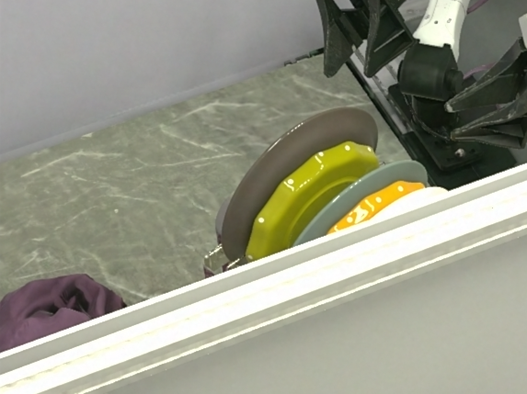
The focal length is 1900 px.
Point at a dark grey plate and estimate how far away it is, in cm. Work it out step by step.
Location: (285, 161)
Edges: (221, 227), (368, 113)
Size in pixels = √((368 - 221)² + (227 - 113)²) = 186 px
Real size ≈ 21.5 cm
Depth = focal length · real size / size in pixels = 1900 · 21.5 / 186 = 219.6 cm
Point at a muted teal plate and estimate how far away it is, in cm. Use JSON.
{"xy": [408, 166], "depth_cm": 209.1}
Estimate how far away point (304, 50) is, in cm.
305.9
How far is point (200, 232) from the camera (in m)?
2.738
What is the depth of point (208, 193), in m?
2.796
